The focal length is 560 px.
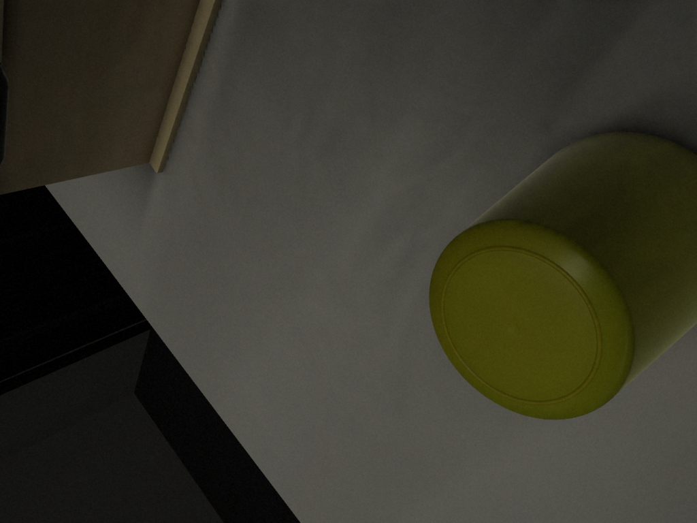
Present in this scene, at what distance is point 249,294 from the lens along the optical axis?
382 millimetres

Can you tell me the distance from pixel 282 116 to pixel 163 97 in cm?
10.0

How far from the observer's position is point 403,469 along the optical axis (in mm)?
332

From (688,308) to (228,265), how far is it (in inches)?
11.56

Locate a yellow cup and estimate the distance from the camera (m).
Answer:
(583, 267), 0.133 m

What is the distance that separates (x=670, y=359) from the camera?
0.208m

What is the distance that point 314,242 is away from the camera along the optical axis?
12.62 inches

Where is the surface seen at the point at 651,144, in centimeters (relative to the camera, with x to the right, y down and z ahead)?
(9.8, -3.8, 18.2)

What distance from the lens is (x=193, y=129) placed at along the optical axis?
365mm

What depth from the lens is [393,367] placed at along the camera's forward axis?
310 millimetres

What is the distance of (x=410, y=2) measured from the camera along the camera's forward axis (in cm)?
23.3

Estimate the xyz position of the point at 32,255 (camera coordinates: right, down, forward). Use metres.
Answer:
(-0.704, -0.014, 1.250)

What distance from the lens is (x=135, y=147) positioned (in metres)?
0.380

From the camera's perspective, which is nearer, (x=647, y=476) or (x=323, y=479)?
(x=647, y=476)

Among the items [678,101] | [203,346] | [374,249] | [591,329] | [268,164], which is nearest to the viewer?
[591,329]

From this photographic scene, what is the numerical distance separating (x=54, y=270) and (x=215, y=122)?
1.140 meters

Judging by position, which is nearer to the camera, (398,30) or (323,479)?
(398,30)

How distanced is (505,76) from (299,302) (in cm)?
18.7
